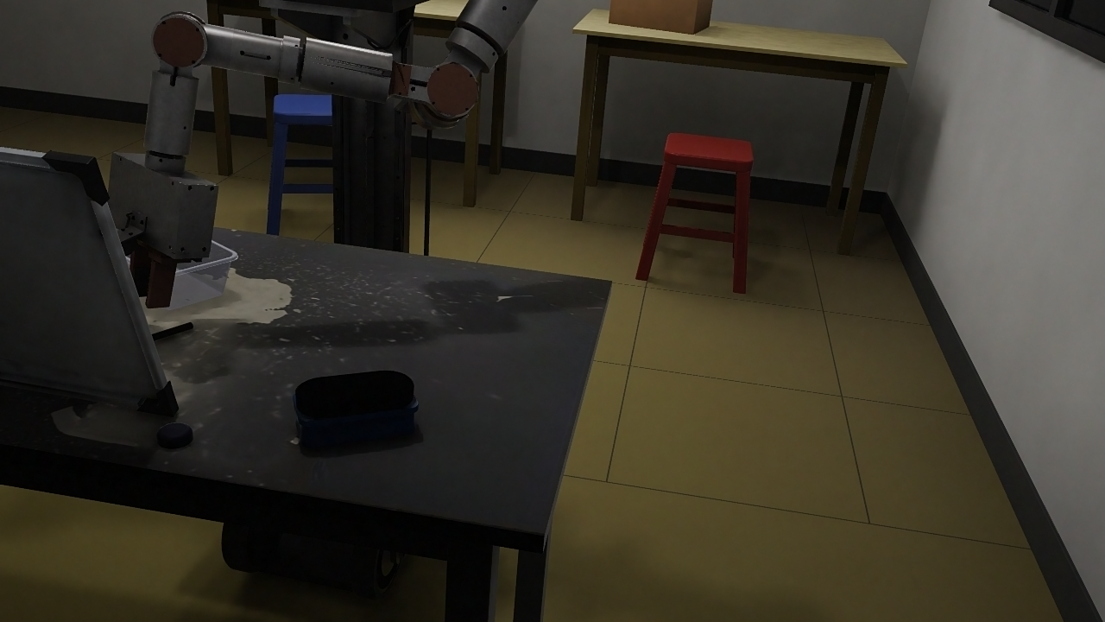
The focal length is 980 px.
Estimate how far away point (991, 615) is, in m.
1.96
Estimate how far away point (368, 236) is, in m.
1.87
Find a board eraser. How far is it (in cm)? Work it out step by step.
Pixel: (391, 402)
Edge pixels: (296, 415), (416, 399)
Apparent size = sqrt((416 - 296)**2 + (415 - 399)**2) = 121 px
Physical size ~ 12.2 cm
Distance = focal length * physical size / apparent size = 980 * 12.2 / 121 = 98.8 cm
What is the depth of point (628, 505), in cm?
220.1
